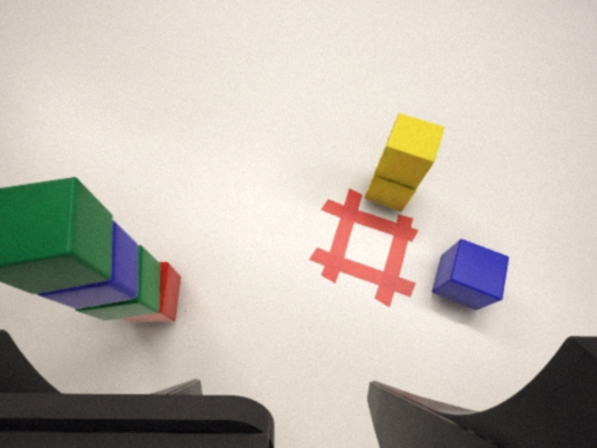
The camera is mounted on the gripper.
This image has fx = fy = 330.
closest to lens, the surface at (239,52) or the blue block at (478,269):
blue block at (478,269)
the yellow block at (416,138) compared to the green block at (34,216), nearer:
green block
camera distance the surface at (381,45) minus the red block at (170,311) (cm):
22.1
deeper of the surface at (483,28) and the surface at (187,137):
surface at (483,28)
depth at the surface at (441,183) (cm):
44.0
distance from camera to the surface at (119,52) (cm):
52.3
